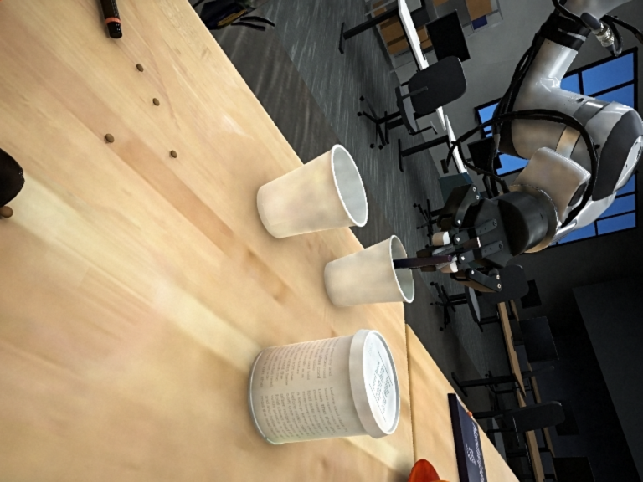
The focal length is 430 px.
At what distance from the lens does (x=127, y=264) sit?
0.848 ft

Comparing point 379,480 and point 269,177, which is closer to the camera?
point 269,177

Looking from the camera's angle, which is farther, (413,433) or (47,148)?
(413,433)

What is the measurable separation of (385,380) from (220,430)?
128 millimetres

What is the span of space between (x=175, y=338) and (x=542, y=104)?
1.686 feet

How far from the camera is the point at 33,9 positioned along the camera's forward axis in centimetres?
24.5

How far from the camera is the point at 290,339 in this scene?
40.3cm

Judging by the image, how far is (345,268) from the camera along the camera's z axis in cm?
49.0

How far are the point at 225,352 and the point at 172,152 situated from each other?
0.154m

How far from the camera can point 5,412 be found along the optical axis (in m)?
0.183

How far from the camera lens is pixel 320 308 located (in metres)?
0.475

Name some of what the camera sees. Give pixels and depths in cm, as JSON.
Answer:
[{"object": "white lidded container", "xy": [323, 402], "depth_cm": 29.9}, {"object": "dark purple pen", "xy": [411, 264], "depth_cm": 45.4}, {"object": "dark blue book", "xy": [475, 473], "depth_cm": 89.7}]

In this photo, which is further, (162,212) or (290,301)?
(290,301)

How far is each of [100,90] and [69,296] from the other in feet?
0.450

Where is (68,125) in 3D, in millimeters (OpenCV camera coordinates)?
(-147, -67, 246)

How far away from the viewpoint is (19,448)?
0.184 metres

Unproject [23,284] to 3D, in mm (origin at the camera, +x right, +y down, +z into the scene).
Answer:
(-142, 21, 202)

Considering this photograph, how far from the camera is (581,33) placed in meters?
0.522
